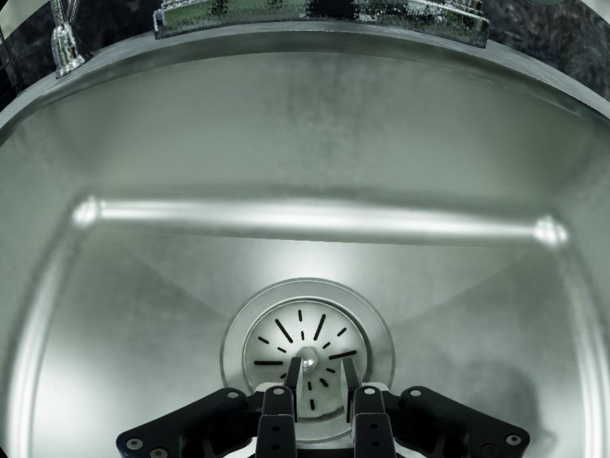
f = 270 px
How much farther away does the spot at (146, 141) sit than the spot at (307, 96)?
Approx. 1.1 inches.
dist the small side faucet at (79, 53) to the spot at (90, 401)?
Approx. 11.5 inches.
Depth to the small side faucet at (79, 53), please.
Approx. 5.6 inches.
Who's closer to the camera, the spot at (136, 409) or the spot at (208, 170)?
The spot at (136, 409).
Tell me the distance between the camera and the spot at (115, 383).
Approx. 5.4 inches.
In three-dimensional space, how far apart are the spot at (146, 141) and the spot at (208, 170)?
Approx. 2.2 inches.
